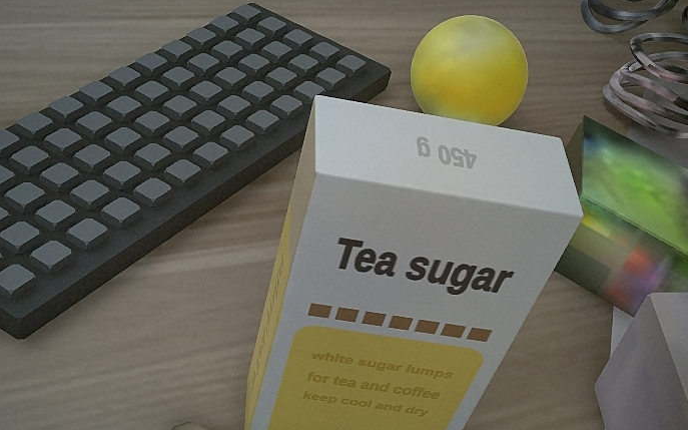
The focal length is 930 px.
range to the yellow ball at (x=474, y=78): 546 mm
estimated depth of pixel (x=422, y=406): 375 mm
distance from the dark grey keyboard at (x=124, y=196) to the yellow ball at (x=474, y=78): 214 mm
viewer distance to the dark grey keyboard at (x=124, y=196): 473 mm
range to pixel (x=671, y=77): 594 mm
